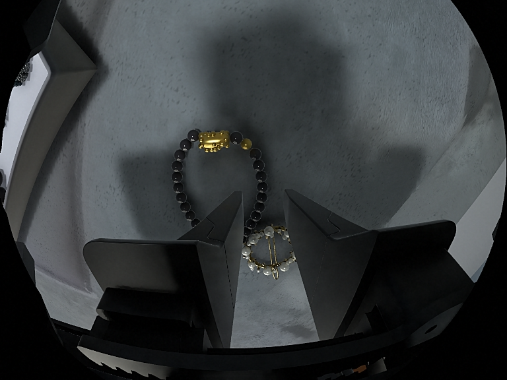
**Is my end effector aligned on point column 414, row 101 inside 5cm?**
no

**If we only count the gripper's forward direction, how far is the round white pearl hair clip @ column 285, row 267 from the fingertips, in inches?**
0.3in

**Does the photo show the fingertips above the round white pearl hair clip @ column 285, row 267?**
yes

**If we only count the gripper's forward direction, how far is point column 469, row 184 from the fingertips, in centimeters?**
5.6cm

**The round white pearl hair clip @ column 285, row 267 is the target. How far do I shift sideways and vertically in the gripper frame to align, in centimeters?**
1.7cm to the right, 5.8cm down

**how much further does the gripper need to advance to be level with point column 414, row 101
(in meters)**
0.016m

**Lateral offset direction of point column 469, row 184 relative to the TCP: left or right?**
right

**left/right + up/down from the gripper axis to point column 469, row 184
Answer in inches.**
9.8in to the right, 0.8in down

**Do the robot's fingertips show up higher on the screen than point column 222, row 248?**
yes

